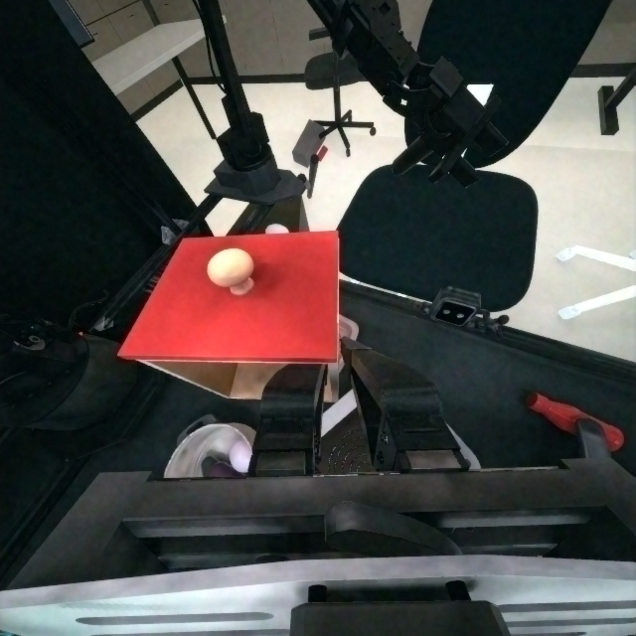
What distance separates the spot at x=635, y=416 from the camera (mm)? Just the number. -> 246
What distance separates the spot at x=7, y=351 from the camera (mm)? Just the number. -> 225
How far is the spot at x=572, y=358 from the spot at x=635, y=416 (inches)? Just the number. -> 3.0
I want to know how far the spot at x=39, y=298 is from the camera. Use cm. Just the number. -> 39.5
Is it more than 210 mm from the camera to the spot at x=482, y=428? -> Yes.
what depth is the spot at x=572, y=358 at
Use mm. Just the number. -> 281
